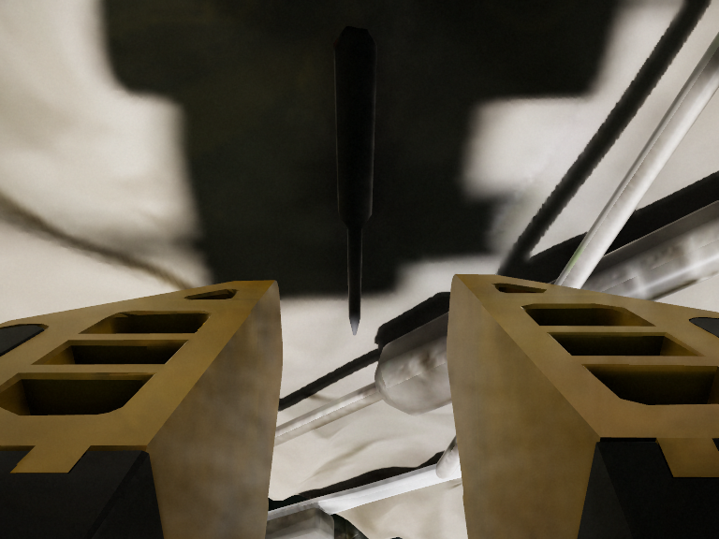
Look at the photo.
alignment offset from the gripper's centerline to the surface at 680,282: right by 6 centimeters, down by 2 centimeters
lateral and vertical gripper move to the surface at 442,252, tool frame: right by 2 centimeters, down by 2 centimeters
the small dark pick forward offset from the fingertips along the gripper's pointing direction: 4 centimeters
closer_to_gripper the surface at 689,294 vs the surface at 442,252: the surface at 442,252
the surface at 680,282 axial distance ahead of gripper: 4 centimeters
